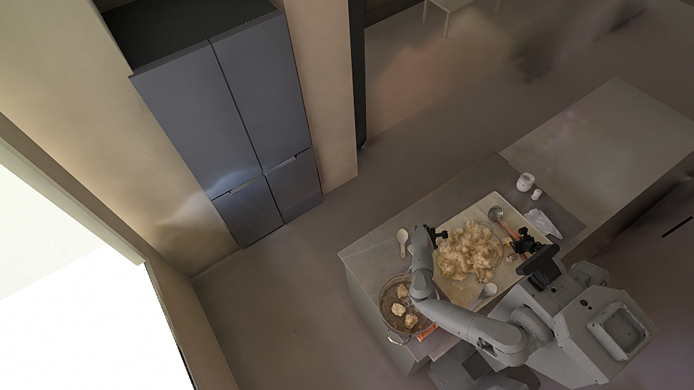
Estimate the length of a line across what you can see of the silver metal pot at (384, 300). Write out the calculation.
True size ≈ 31.7 cm
Edges: (390, 277), (414, 336)
Apparent size = √((414 - 390)² + (336 - 277)²) = 64 px
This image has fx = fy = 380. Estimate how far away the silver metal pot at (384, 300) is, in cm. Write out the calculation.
Depth = focal length · true size / apparent size = 380 · 31.7 / 64 = 188.2 cm
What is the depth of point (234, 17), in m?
1.999
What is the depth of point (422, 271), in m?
1.751
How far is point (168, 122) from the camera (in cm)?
204.7
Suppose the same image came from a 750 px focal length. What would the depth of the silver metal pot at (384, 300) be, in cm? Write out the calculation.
Depth = focal length · true size / apparent size = 750 · 31.7 / 64 = 371.5 cm
